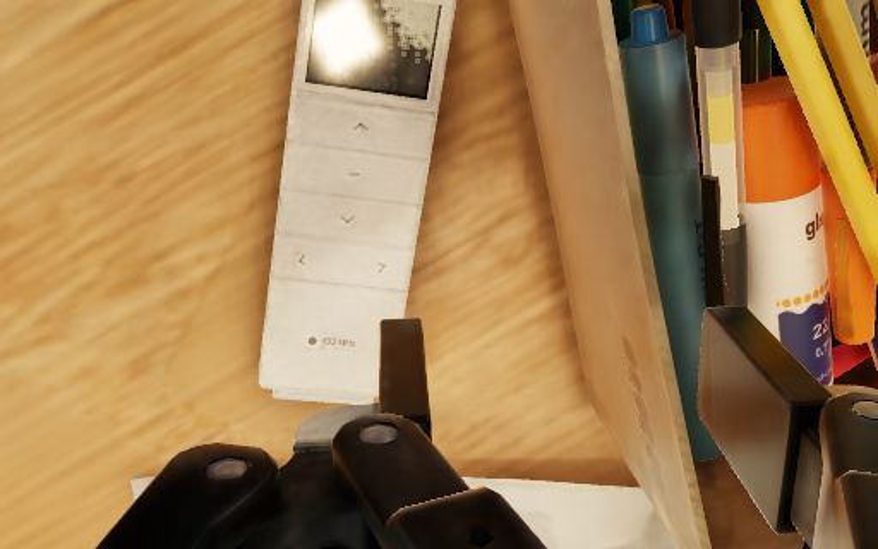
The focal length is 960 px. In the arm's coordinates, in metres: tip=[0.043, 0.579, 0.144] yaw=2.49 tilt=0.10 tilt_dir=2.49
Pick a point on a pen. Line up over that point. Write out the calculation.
Pen: pixel (726, 259)
Where the gripper would land: (436, 167)
Error right in the image ≈ 0.063 m
Error up in the image ≈ -0.010 m
Image right, in the arm's axes = (cos(yaw), sin(yaw)) = (cos(2.49), sin(2.49)) = (-0.795, 0.606)
Image up, in the arm's axes = (-sin(yaw), cos(yaw)) = (-0.606, -0.795)
Move = error right × image right + error up × image up = 0.063 × (-0.795, 0.606) + (-0.010) × (-0.606, -0.795) = (-0.044, 0.046) m
Target = tip + move = (0.043, 0.579) + (-0.044, 0.046) = (-0.001, 0.625) m
Distance to move = √((-0.044)² + 0.046²) = 0.064 m
Already lined up (within 0.02 m)? 0.064 ≥ 0.02, so no
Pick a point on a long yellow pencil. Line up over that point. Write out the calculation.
Long yellow pencil: pixel (834, 144)
Where the gripper would land: (436, 167)
Error right in the image ≈ 0.079 m
Error up in the image ≈ 0.022 m
Image right, in the arm's axes = (cos(yaw), sin(yaw)) = (cos(2.49), sin(2.49)) = (-0.795, 0.606)
Image up, in the arm's axes = (-sin(yaw), cos(yaw)) = (-0.606, -0.795)
Move = error right × image right + error up × image up = 0.079 × (-0.795, 0.606) + 0.022 × (-0.606, -0.795) = (-0.076, 0.030) m
Target = tip + move = (0.043, 0.579) + (-0.076, 0.030) = (-0.033, 0.609) m
Distance to move = √((-0.076)² + 0.030²) = 0.082 m
Already lined up (within 0.02 m)? 0.082 ≥ 0.02, so no
